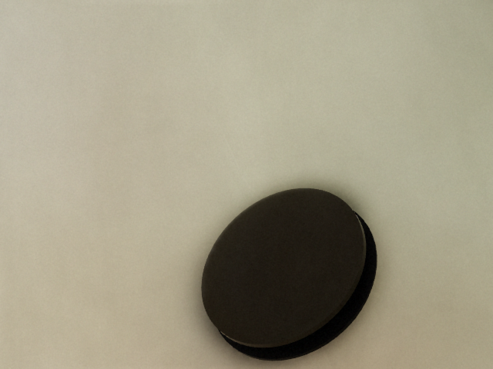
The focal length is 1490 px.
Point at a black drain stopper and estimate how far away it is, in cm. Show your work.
Pixel: (263, 257)
Edge pixels: (220, 331), (347, 204)
Span in the image = sqrt((347 - 220)^2 + (331 - 204)^2) = 180 px
Actual span ≈ 6.5 cm
Depth = focal length * actual span / span in the image = 1490 * 6.5 / 180 = 53.8 cm
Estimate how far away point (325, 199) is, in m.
0.55
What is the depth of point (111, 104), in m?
0.65
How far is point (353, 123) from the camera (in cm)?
58.1
